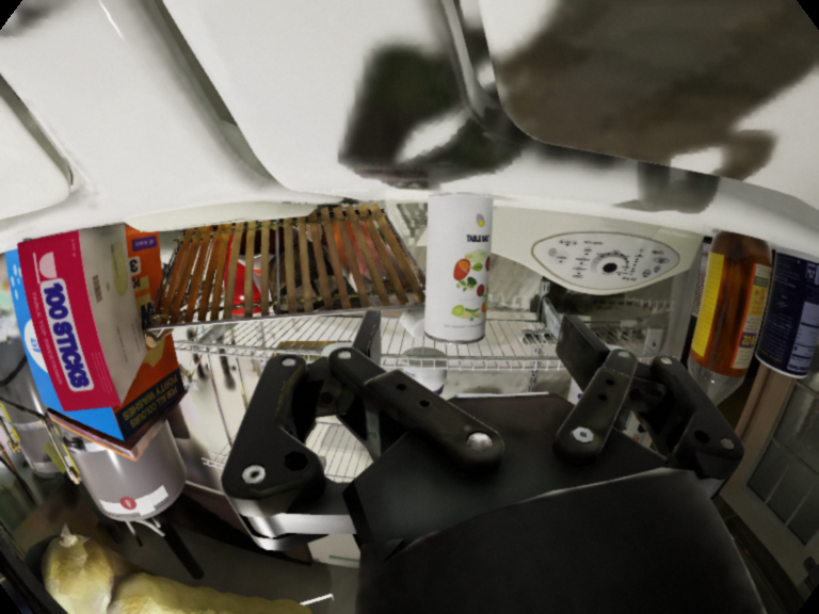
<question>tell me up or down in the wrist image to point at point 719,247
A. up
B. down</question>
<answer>A. up</answer>
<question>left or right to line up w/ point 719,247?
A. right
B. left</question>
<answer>A. right</answer>
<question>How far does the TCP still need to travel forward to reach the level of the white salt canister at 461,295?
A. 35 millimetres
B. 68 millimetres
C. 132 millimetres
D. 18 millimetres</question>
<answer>A. 35 millimetres</answer>
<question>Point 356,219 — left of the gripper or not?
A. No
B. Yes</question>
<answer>B. Yes</answer>
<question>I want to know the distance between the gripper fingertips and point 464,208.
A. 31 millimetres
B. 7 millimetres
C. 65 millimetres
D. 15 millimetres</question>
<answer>C. 65 millimetres</answer>
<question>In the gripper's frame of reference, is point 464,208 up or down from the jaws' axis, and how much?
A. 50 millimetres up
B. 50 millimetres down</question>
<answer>A. 50 millimetres up</answer>
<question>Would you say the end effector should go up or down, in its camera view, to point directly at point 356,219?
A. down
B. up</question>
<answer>B. up</answer>
